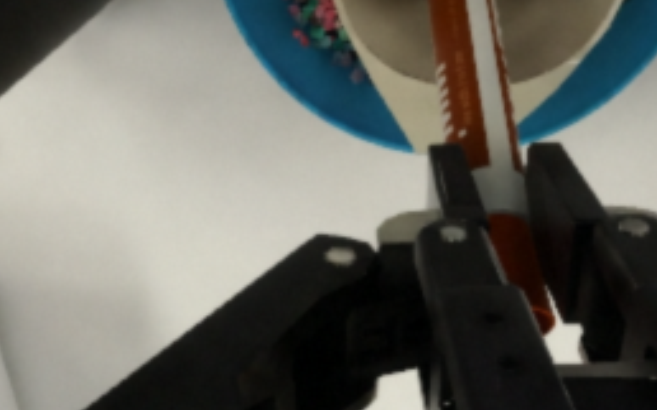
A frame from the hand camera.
Question: Which of these two is further from the camera: the surface at (34, 360), the marker seen at (500, 187)?
Answer: the surface at (34, 360)

Question: Give me the depth of the surface at (388, 187).
Answer: 39.4 cm

Question: Now find how far the marker seen at (500, 187) is from the surface at (523, 365).
Answer: 8.1 cm

Question: How far do you reckon the surface at (388, 187) is from the surface at (21, 205)?
Answer: 18.3 cm

Question: I need to know: is the surface at (592, 367) over 8 cm from the camera? Write 1 for yes and 0 for no.
Answer: 1

Question: Say the depth of the surface at (21, 205).
Answer: 40.6 cm

Question: How far is the surface at (161, 128) from me, looking through this camera?
Answer: 38.4 cm

Question: Is the surface at (233, 199) nearer than 20 cm to the camera or not? Write 1 for yes and 0 for no.
Answer: 0

